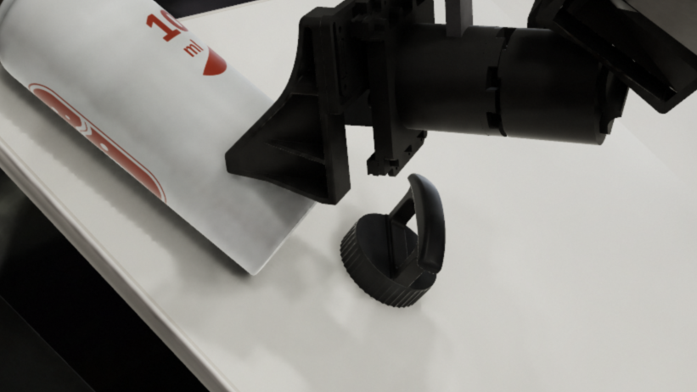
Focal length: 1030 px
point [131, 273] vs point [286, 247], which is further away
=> Point [286, 247] is further.
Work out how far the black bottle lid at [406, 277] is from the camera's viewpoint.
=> It's about 68.6 cm away.
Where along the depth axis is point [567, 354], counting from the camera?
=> It's about 79.2 cm away.
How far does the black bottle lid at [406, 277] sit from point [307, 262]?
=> It comes to 6.6 cm.
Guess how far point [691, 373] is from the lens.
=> 88.4 cm or so.
